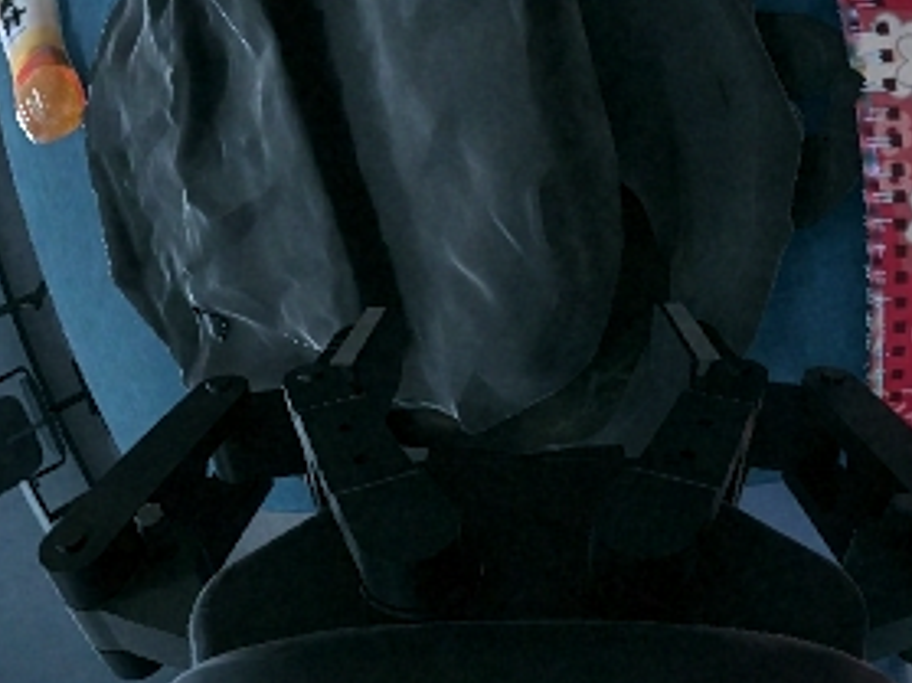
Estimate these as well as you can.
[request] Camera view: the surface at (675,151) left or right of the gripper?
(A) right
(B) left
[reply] A
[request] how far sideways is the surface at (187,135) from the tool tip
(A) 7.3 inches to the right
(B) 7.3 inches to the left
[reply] B
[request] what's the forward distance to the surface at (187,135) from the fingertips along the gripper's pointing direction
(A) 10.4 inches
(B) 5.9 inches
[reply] B
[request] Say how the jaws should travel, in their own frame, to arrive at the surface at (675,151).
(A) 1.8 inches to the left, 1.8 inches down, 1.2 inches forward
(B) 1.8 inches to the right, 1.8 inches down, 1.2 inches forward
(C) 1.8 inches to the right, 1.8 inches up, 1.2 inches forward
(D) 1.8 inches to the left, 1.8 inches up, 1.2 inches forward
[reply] C
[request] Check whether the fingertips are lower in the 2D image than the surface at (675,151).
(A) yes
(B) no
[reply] A
